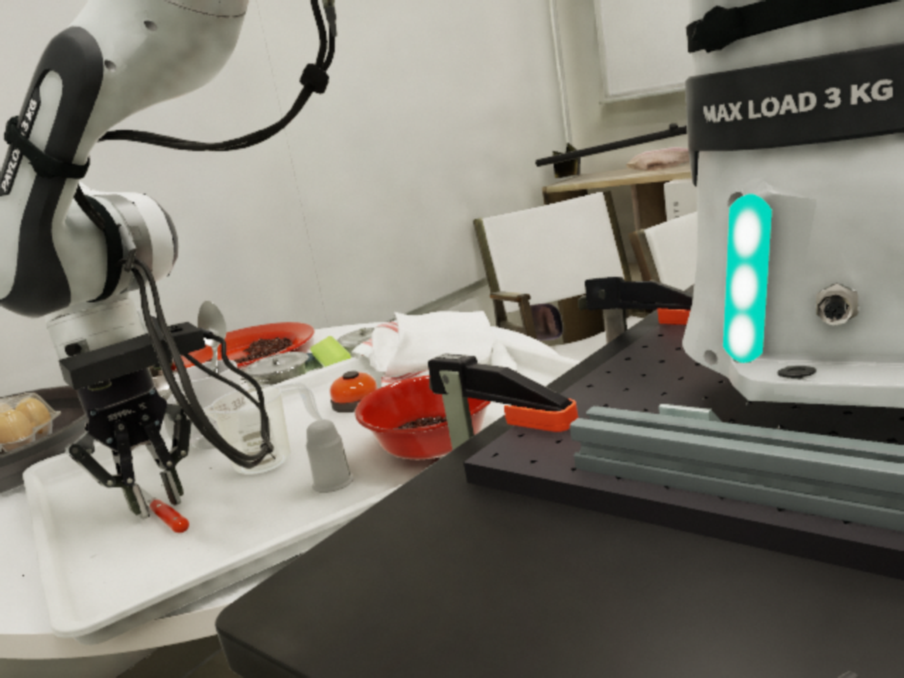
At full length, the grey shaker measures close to 77 mm.
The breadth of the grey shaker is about 39 mm.
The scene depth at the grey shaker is 803 mm.
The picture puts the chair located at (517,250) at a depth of 2369 mm.
